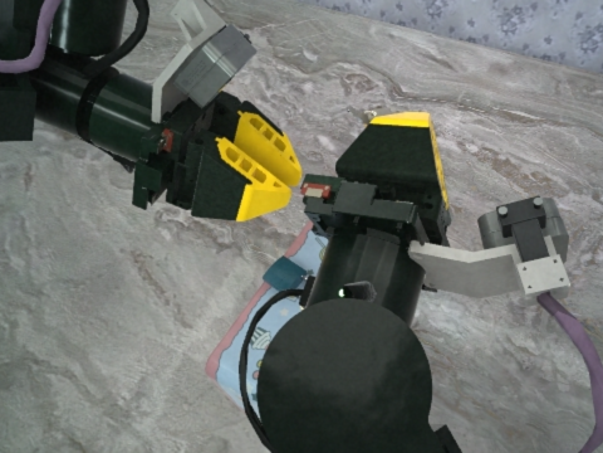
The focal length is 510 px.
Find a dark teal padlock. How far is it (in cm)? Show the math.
Position in the image: (288, 276)
Opposite edges: (271, 266), (298, 285)
Apparent size = sqrt((298 - 271)**2 + (285 - 266)**2) = 33 px
Physical size ~ 2.6 cm
Depth = focal length * physical size / apparent size = 510 * 2.6 / 33 = 40.2 cm
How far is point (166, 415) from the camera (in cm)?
46.7
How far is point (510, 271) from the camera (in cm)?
25.9
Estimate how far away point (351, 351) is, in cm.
16.7
